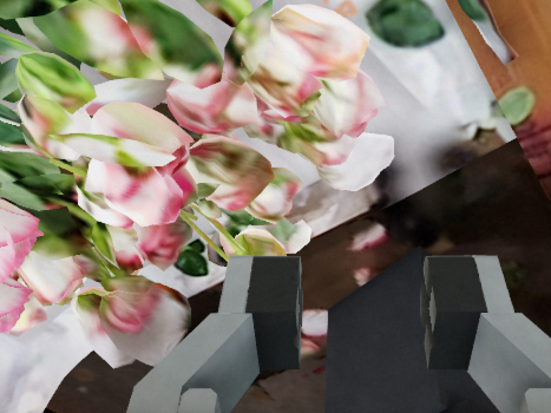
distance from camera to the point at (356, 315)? 0.654 m
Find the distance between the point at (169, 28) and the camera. 0.377 m
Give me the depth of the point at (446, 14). 0.471 m
